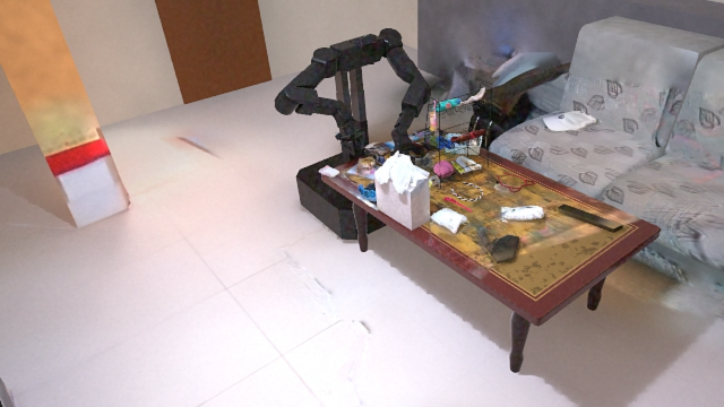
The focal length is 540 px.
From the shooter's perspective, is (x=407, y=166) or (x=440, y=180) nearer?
(x=407, y=166)

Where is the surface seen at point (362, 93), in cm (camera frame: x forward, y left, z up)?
(299.5, -0.3, 61.5)

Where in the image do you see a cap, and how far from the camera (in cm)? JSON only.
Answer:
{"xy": [556, 121], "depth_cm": 325.0}

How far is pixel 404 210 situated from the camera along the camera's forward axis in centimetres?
234.0

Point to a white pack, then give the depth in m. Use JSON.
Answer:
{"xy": [447, 217], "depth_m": 2.372}

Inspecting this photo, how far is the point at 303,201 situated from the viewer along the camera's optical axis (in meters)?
3.373

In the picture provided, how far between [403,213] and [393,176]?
0.168 m

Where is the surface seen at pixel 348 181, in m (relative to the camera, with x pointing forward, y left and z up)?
(2.736, 0.066, 0.112)

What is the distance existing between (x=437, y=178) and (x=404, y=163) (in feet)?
1.204

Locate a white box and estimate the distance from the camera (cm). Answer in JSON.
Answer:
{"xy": [408, 193], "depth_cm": 226.6}

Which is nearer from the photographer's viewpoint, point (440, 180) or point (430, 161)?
point (440, 180)

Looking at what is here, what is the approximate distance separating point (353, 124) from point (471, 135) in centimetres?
56.5

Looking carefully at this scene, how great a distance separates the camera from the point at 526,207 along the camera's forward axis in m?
2.407

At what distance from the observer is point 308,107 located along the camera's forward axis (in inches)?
96.77

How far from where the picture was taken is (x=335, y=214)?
9.961 ft

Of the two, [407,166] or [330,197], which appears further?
[330,197]

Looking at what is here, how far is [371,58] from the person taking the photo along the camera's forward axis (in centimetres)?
277.3

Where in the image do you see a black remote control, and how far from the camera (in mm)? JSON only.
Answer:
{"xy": [596, 221], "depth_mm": 2280}

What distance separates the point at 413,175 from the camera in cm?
227.1

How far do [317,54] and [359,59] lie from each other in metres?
0.229

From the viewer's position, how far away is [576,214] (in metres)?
2.331
